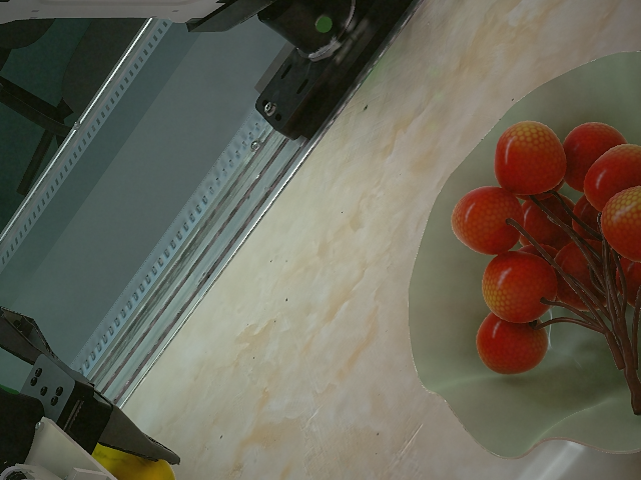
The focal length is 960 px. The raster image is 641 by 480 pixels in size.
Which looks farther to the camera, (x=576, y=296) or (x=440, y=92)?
(x=440, y=92)

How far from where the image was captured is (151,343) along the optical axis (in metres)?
0.898

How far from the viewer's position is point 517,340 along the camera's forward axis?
0.502 m

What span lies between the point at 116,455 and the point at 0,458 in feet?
0.345

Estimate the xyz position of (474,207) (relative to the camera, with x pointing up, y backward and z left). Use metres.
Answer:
(0.017, -0.500, -0.080)

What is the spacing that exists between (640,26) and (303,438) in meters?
0.357

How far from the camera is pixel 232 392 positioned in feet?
2.521

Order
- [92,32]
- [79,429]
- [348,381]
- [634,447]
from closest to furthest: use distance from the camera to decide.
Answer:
[634,447] < [79,429] < [348,381] < [92,32]

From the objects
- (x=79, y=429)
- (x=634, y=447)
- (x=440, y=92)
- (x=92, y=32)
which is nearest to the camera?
(x=634, y=447)

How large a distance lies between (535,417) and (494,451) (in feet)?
0.112

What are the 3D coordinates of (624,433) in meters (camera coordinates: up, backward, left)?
(-0.089, -0.440, -0.139)

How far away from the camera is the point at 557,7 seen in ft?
2.224

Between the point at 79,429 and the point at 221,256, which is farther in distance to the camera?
the point at 221,256

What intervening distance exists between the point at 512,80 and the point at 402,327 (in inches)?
7.55

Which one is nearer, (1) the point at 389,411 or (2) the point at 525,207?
(2) the point at 525,207

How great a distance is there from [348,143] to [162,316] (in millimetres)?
252

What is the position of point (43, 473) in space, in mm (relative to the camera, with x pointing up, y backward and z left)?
(-123, -506, 146)

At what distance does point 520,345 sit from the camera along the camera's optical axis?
502mm

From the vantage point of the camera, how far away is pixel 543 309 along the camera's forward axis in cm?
49.9

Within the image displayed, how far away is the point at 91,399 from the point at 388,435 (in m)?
0.191

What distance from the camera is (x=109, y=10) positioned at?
0.678 metres

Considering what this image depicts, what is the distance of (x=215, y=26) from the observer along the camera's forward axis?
0.779m

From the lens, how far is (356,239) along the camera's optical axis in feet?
2.412
